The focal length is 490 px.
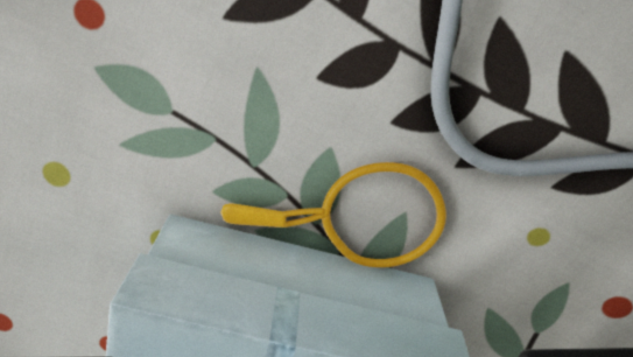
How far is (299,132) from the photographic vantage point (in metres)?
0.23

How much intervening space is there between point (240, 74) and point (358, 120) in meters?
0.06

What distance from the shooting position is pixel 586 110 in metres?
0.22

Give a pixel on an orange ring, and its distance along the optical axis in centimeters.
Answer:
[273,217], 24.0 centimeters

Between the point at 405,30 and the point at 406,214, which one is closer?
the point at 405,30

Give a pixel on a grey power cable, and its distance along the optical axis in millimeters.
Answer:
(441,72), 197 millimeters

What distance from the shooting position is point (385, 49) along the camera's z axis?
209 millimetres

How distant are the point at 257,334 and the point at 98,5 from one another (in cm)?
15.1

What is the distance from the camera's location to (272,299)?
20.8 cm

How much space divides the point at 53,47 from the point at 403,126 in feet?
0.53

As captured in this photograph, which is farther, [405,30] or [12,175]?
[12,175]

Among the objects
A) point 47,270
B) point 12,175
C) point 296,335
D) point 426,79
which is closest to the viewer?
point 296,335

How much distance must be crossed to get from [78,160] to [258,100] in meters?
0.10

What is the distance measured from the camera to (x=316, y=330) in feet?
0.65

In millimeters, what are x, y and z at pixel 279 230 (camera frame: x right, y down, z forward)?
(-19, 27, 251)

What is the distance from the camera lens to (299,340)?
0.630ft

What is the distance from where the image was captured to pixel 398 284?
24.9 cm

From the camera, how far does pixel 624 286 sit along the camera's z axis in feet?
0.85

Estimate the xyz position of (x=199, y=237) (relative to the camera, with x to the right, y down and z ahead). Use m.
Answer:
(-0.057, 0.029, 0.237)
